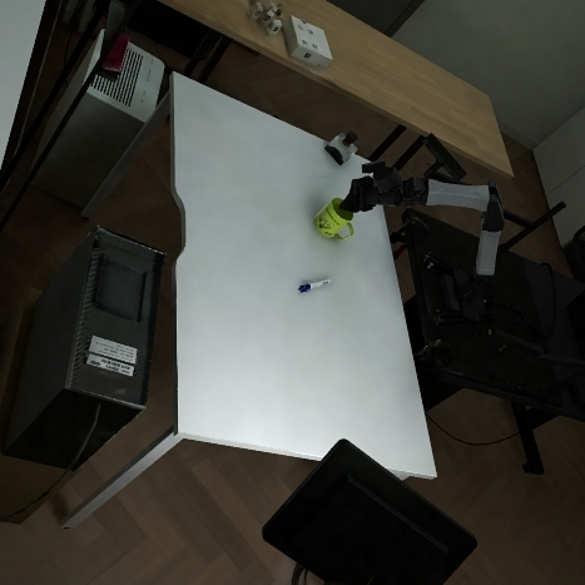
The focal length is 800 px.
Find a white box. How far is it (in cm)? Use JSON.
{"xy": [302, 46], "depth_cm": 296.6}
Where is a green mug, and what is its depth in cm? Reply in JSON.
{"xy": [337, 221], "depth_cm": 242.0}
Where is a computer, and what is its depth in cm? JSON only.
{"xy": [89, 308], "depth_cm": 167.5}
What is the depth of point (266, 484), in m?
2.75
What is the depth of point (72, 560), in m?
2.20
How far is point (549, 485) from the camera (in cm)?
378.0
